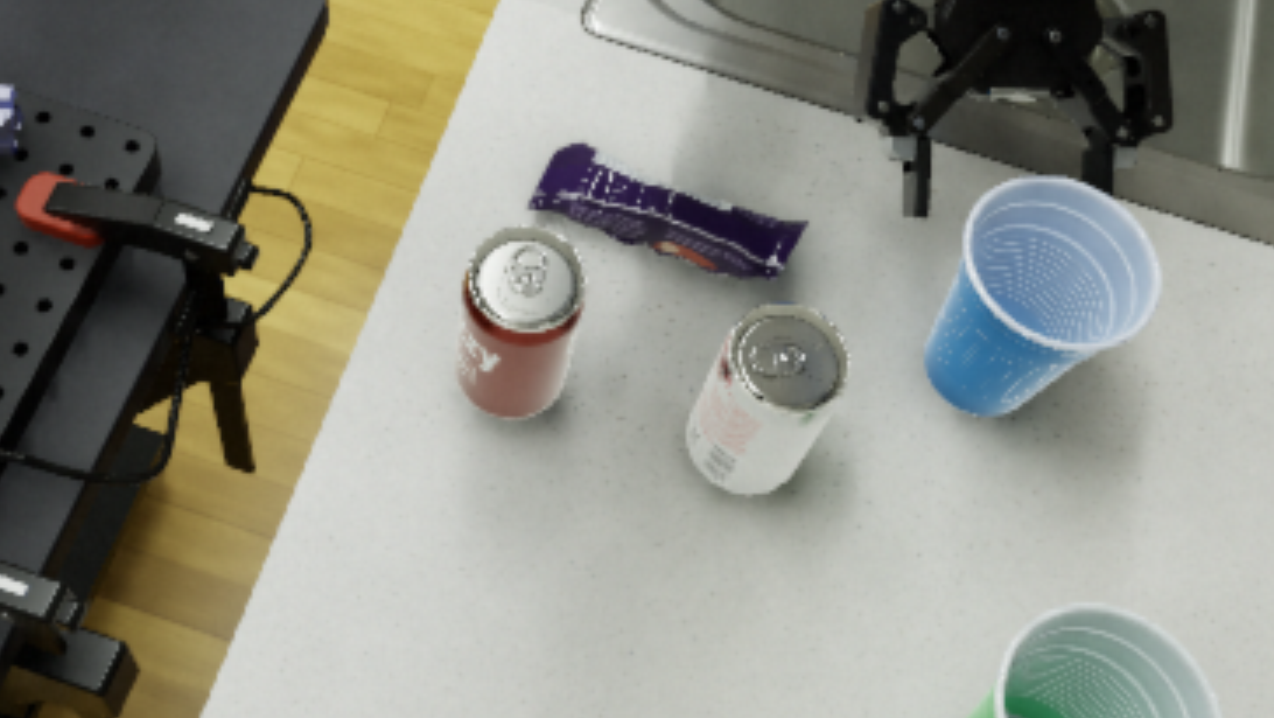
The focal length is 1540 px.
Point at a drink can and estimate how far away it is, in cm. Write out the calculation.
Pixel: (533, 267)
Opposite edges: (462, 308), (577, 337)
Size in the image = √((577 - 462)² + (337 - 308)²) = 119 px
True size ≈ 5.3 cm
Distance from the camera = focal length · true size / size in the image = 1540 · 5.3 / 119 = 68.6 cm
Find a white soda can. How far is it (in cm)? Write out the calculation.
Pixel: (768, 376)
Opposite edges: (711, 369), (822, 425)
Size in the image = √((822 - 711)² + (425 - 369)²) = 124 px
True size ≈ 5.5 cm
Distance from the camera = focal length · true size / size in the image = 1540 · 5.5 / 124 = 68.3 cm
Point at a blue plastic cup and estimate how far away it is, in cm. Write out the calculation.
Pixel: (1034, 260)
Opposite edges: (924, 345), (1134, 221)
Size in the image = √((1134 - 924)² + (345 - 221)²) = 244 px
True size ≈ 12.3 cm
Distance from the camera = focal length · true size / size in the image = 1540 · 12.3 / 244 = 77.6 cm
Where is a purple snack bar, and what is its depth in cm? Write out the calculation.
Pixel: (708, 225)
Opposite edges: (543, 172), (787, 258)
Size in the image = √((787 - 543)² + (258 - 172)²) = 259 px
True size ≈ 13.8 cm
Distance from the camera = focal length · true size / size in the image = 1540 · 13.8 / 259 = 82.1 cm
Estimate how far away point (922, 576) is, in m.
0.740
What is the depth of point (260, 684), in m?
0.688
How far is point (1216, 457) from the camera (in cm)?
78.5
